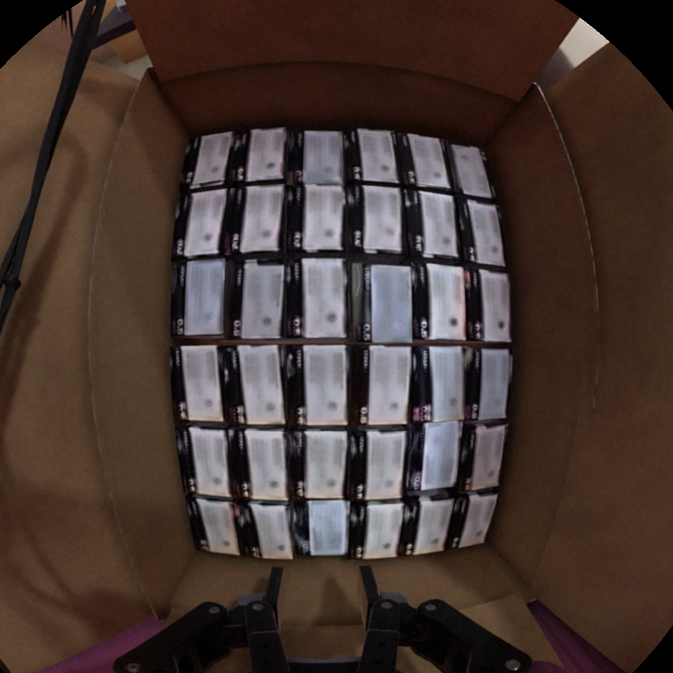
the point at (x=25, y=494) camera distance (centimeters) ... 6.5
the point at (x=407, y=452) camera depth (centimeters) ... 18.2
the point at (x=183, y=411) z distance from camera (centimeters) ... 17.5
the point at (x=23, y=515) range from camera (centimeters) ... 6.1
